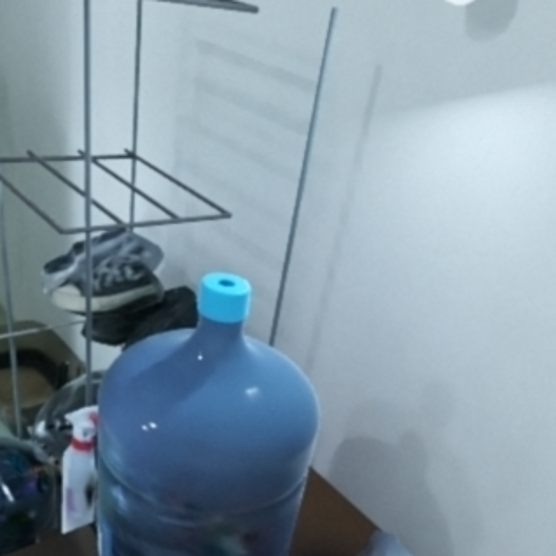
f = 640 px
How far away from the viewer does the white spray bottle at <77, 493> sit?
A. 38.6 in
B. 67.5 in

A

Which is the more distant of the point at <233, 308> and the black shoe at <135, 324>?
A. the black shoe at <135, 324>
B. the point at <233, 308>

A

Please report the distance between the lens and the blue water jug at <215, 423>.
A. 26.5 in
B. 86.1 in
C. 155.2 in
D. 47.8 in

A

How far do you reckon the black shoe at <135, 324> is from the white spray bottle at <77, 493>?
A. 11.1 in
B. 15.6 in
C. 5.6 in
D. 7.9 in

B

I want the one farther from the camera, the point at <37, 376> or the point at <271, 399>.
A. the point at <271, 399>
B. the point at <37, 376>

B

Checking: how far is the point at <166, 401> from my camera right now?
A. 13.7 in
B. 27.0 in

B

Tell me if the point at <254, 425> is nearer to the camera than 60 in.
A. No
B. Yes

B

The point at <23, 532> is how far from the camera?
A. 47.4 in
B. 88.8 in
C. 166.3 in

A

